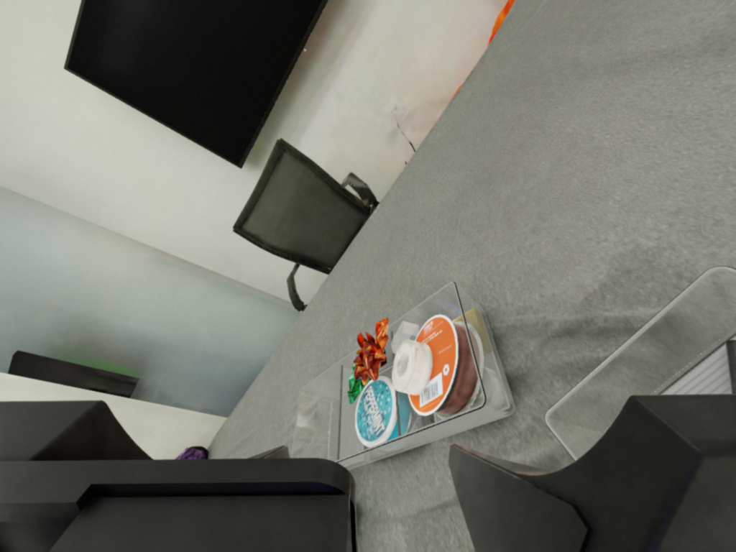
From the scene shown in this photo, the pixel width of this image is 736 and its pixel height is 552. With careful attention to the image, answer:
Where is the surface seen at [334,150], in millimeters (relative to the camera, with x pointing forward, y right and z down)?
(1770, -186, -699)

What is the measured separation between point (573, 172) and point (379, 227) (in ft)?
1.244

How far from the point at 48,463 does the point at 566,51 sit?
57.4 cm

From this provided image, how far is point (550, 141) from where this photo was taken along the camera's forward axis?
37.2 cm

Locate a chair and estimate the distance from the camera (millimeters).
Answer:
(299, 232), 1422 millimeters

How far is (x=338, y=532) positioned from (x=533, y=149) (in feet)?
1.477

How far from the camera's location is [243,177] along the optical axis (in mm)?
1750

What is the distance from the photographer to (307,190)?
1.365 m

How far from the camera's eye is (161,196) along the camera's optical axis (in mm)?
1720

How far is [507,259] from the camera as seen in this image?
0.354 m

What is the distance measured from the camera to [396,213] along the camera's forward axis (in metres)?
0.624

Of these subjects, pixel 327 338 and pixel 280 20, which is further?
pixel 280 20

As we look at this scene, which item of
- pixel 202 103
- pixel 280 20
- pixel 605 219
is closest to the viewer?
pixel 605 219

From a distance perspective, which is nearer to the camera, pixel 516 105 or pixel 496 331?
pixel 496 331

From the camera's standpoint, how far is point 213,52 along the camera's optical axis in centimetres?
133.8

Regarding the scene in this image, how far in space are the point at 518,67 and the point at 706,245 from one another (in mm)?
402

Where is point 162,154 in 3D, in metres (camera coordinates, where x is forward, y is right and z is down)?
(1.615, -1.047, -0.620)

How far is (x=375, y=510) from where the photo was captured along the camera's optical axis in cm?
36.2
